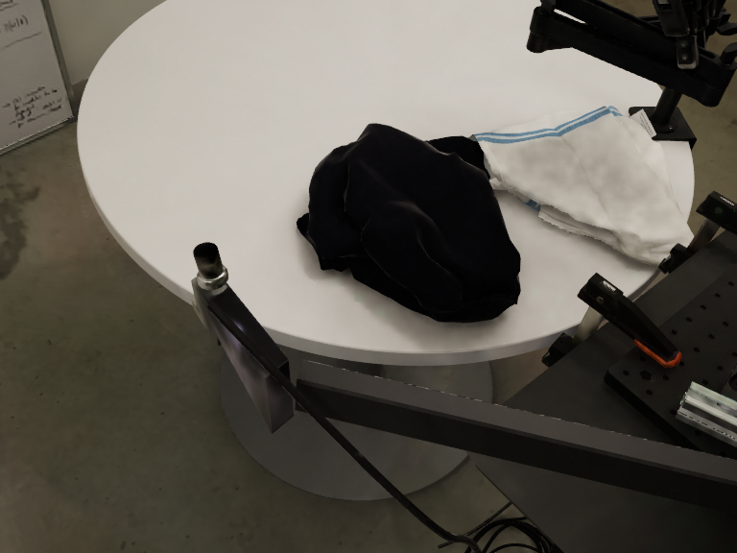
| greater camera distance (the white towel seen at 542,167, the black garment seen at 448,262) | The white towel |
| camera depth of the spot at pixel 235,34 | 4 ft |
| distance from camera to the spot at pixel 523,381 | 6 ft |
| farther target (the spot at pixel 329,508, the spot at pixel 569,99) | The spot at pixel 329,508 |
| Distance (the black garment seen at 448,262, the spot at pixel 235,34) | 2 ft |
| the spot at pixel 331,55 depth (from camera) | 4 ft |
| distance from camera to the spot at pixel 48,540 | 5 ft |
